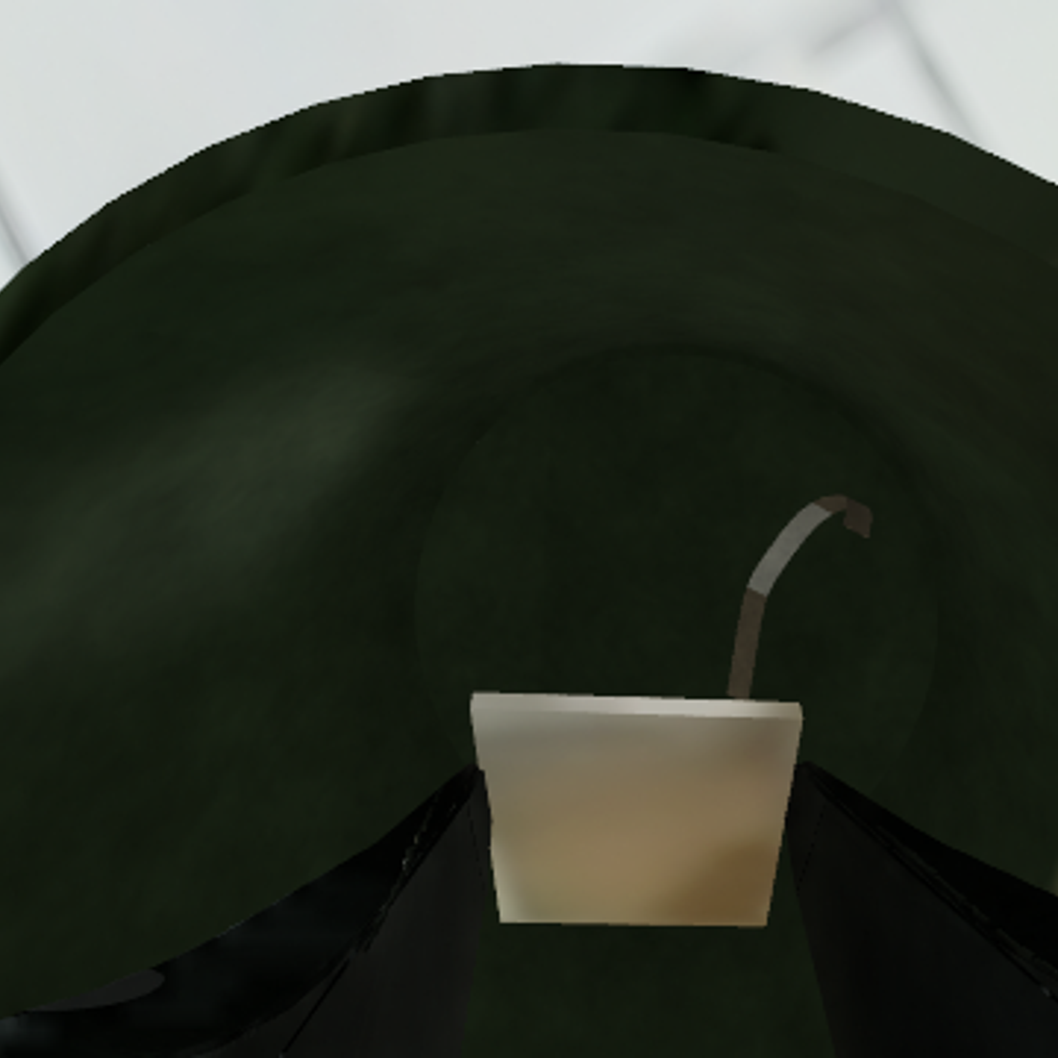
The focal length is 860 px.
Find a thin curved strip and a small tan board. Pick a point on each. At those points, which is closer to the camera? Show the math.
Thin curved strip: pixel (762, 574), depth ~ 26.7 cm
Small tan board: pixel (671, 794), depth ~ 12.9 cm
Depths: 12.9 < 26.7
Answer: small tan board
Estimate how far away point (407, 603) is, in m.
0.288
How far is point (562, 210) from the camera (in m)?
0.139
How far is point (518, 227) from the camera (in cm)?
14.8
